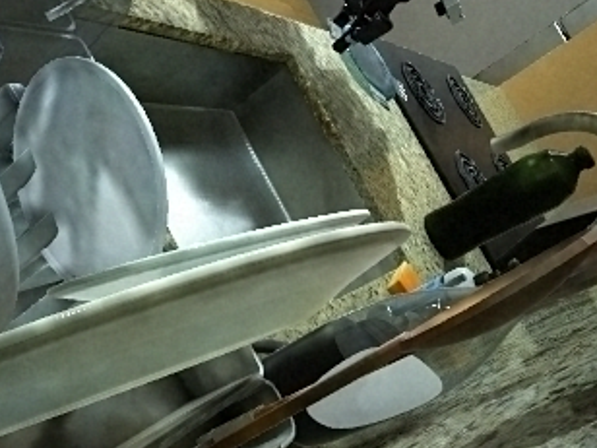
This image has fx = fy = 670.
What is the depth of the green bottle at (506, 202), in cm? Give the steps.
Physical span ≈ 9.6 cm
Opposite edges: (492, 175), (518, 226)
Apparent span = √((518 - 492)² + (226 - 175)²) = 57 px
Distance = focal length · physical span / apparent span = 670 · 9.6 / 57 = 112.8 cm
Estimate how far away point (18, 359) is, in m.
0.17
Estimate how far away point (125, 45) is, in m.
0.81
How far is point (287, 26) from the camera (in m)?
1.15
